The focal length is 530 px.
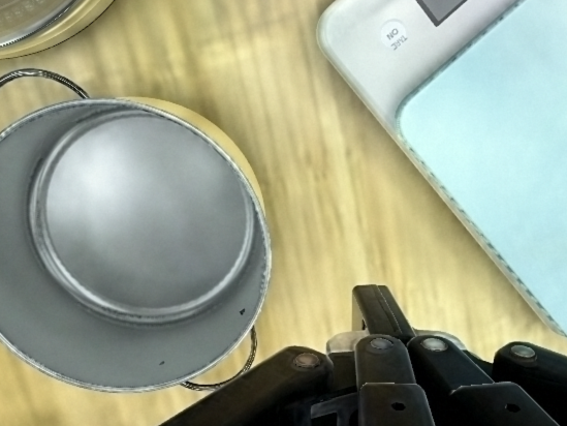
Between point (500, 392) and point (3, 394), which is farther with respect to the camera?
point (3, 394)

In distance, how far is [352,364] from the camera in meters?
0.124

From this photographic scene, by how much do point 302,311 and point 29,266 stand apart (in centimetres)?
13.3

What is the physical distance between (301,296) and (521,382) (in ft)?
0.541

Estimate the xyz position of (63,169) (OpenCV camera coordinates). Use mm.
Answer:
(-103, -21, 250)

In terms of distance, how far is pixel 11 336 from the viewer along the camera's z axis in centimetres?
21.4

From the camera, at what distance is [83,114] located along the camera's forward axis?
240 mm

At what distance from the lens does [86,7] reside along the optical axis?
0.211 meters

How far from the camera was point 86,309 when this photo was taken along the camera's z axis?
0.863 ft

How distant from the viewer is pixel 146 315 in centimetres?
26.9

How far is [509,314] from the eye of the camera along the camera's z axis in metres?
0.278

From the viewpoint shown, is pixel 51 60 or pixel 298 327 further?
pixel 298 327

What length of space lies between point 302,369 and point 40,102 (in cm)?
19.3

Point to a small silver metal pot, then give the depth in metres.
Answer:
[50,223], 0.257 metres

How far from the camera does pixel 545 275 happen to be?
0.245m

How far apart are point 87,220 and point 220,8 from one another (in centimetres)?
11.7

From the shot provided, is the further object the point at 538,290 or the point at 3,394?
the point at 3,394

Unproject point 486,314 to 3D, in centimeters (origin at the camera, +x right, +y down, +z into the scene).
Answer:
(10.6, 5.3, 27.7)
